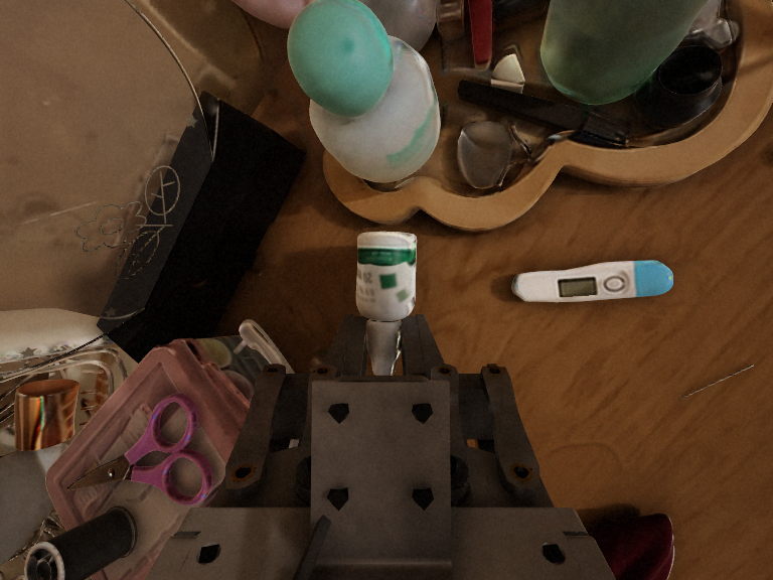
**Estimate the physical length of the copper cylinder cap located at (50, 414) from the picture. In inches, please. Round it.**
2

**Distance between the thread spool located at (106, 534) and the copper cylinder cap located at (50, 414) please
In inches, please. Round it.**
4

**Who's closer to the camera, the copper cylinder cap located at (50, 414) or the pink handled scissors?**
pink handled scissors

